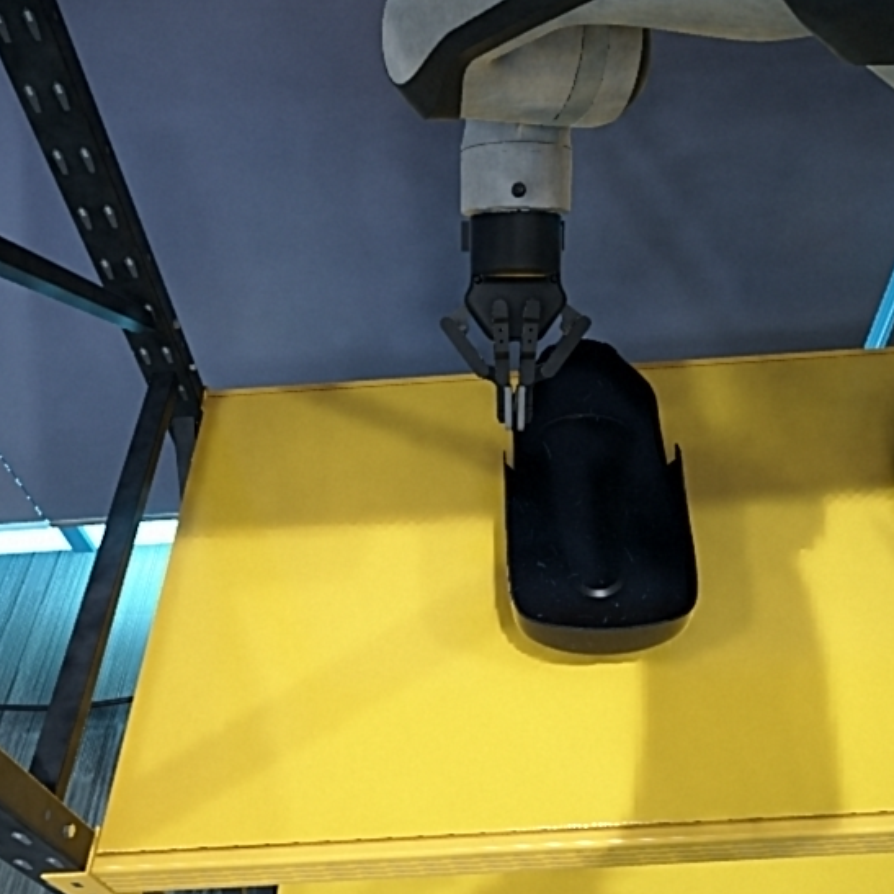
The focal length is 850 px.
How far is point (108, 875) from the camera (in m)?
0.604
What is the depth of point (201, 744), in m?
0.655
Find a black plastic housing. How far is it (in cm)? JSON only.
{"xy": [607, 515], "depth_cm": 70.7}
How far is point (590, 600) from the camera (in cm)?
65.9
